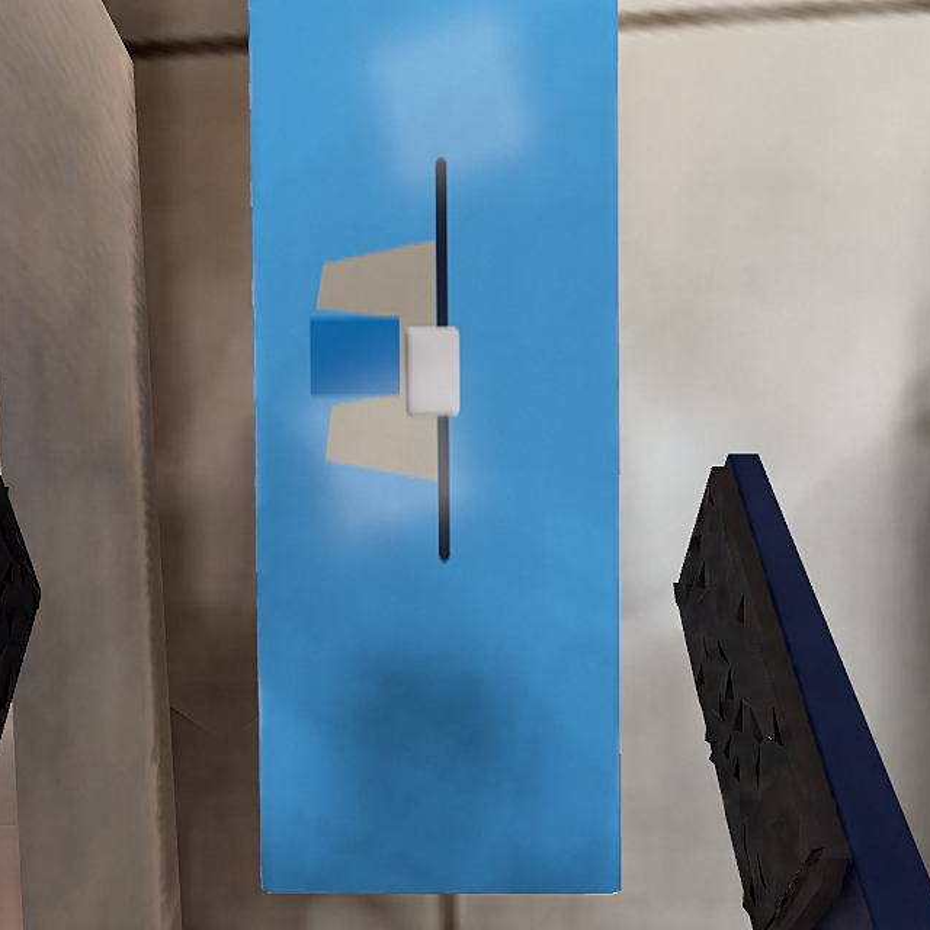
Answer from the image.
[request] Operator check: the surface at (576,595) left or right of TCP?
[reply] My answer: right.
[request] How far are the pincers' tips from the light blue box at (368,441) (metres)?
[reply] Something like 0.029 meters.
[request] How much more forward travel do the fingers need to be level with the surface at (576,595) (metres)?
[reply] Something like 0.011 meters.
